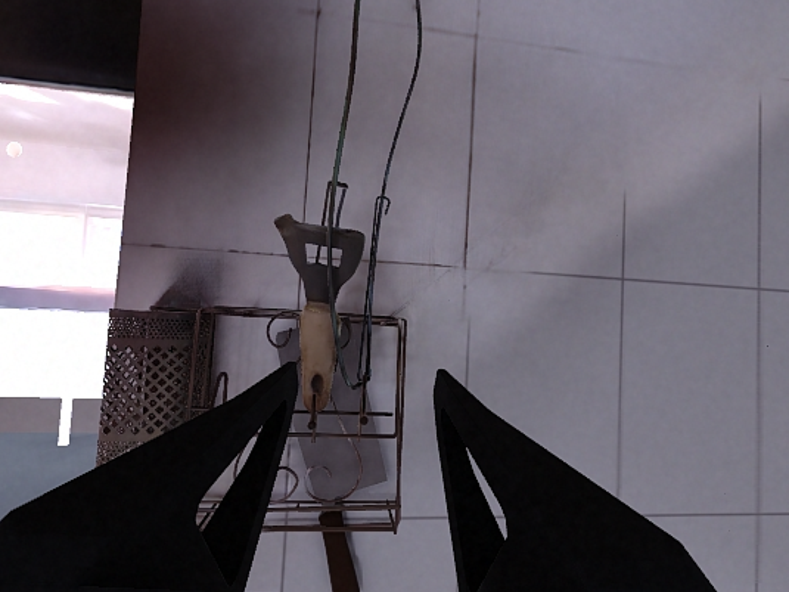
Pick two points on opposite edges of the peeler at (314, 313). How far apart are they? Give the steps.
Real size ≈ 13.2 cm
Opposite edges: (300, 223), (328, 403)
Size in pixels = √((328 - 300)² + (403 - 223)²) = 182 px
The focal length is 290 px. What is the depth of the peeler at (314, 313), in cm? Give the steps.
Distance from the camera = focal length × real size / size in pixels = 290 × 13.2 / 182 = 21.0 cm
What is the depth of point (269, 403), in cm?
8.7
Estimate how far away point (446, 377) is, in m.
0.103
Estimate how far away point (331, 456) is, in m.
0.317
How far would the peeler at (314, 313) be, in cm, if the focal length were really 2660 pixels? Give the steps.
Distance from the camera = focal length × real size / size in pixels = 2660 × 13.2 / 182 = 192.9 cm
